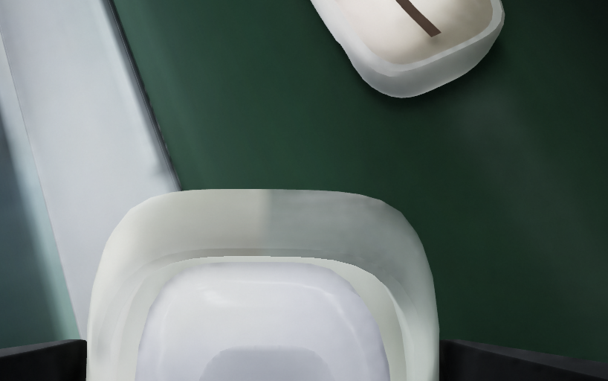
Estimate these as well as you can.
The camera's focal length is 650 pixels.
Depth to point (275, 353), please.
[a] 64 millimetres
[b] 139 millimetres
a
What's the camera depth reading for point (128, 257)?
[a] 37 millimetres
[b] 67 millimetres
[c] 120 millimetres
[d] 215 millimetres
b
Point (185, 248) or point (4, 152), which one's closer?
[a] point (4, 152)
[b] point (185, 248)
b
Report the depth value at point (237, 362).
[a] 65 millimetres
[b] 138 millimetres
[c] 293 millimetres
[d] 625 millimetres
a
What distance is point (548, 277) from the camera at?
[a] 172 millimetres
[b] 89 millimetres
[c] 46 millimetres
a
How far away does point (239, 317) sit from the point where this was shot?
[a] 34 millimetres
[b] 64 millimetres
b
